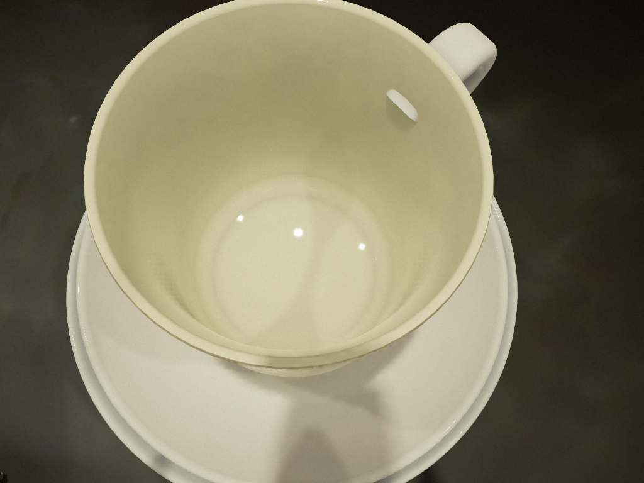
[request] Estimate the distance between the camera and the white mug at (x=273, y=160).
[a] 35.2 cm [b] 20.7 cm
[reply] [b]
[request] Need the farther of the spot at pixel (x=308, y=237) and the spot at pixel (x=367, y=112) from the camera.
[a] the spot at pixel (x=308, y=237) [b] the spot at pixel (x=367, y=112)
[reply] [a]
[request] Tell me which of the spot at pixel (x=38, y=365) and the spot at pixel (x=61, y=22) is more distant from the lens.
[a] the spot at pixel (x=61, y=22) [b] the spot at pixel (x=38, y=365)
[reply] [a]
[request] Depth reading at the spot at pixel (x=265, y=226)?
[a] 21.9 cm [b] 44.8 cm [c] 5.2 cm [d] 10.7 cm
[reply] [a]
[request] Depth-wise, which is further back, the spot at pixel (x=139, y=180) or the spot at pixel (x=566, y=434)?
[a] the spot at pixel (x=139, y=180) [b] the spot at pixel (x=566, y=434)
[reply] [b]
